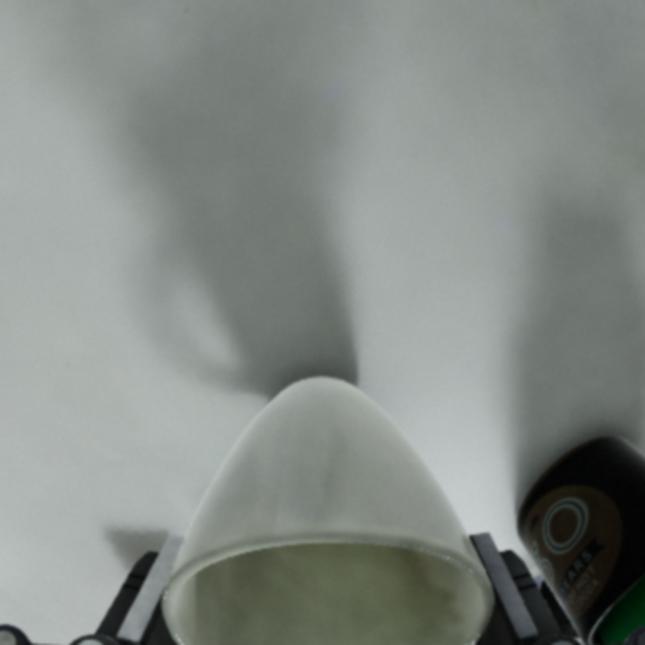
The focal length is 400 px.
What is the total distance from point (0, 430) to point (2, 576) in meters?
0.196

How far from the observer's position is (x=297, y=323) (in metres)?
0.173

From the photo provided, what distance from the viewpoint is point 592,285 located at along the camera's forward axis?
169mm

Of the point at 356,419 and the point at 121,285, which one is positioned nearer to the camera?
the point at 356,419

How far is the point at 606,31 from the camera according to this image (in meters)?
0.134

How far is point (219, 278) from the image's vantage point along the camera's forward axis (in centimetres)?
16.8

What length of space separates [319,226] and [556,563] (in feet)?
0.655

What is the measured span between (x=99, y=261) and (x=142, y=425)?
8.3cm

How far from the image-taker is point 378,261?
0.544 feet

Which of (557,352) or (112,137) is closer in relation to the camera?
(112,137)

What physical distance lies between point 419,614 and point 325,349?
113 millimetres

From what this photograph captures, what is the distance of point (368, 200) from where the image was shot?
16.0 cm

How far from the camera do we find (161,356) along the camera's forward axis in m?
0.177

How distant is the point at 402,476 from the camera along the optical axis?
0.263 feet

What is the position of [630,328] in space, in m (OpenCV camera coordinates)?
(0.166, 0.009, 0.175)

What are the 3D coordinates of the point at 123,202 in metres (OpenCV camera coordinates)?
(-0.090, -0.051, 0.159)

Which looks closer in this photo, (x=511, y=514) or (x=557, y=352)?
(x=557, y=352)

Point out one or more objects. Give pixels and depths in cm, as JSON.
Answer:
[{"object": "black mug", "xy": [568, 528], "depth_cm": 15.6}, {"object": "white mug", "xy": [376, 597], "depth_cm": 10.7}]
